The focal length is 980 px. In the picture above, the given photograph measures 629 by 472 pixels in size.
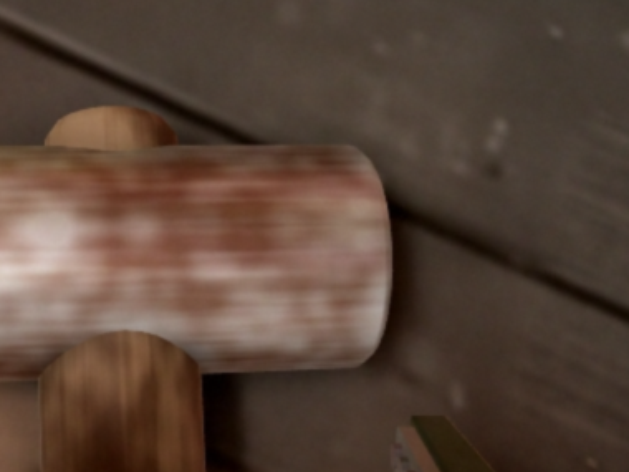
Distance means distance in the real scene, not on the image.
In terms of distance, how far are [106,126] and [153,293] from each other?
0.037 m

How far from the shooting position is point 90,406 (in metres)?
0.173

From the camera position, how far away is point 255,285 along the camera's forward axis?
18.1cm

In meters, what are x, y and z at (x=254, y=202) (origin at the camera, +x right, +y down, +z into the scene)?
(-0.011, -0.006, 0.183)

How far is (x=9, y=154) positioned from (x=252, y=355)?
0.199 feet

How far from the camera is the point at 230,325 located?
0.599ft

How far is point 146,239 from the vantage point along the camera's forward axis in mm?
176

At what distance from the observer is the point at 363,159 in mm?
197

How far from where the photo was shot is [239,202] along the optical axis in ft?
0.599

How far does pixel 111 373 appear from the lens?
0.573 ft

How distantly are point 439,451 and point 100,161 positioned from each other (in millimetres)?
93

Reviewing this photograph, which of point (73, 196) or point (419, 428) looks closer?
point (419, 428)

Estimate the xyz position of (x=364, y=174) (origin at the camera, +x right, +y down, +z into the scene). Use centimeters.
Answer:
(1.0, -1.2, 19.3)

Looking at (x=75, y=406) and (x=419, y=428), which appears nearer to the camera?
(x=419, y=428)

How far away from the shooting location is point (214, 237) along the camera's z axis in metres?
0.179

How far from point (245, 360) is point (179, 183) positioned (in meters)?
0.037

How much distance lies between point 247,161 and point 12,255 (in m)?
0.049

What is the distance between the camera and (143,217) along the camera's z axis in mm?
177

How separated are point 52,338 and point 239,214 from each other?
4.1 centimetres

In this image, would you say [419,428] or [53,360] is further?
[53,360]

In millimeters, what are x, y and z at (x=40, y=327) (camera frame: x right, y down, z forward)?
(-49, 17, 173)
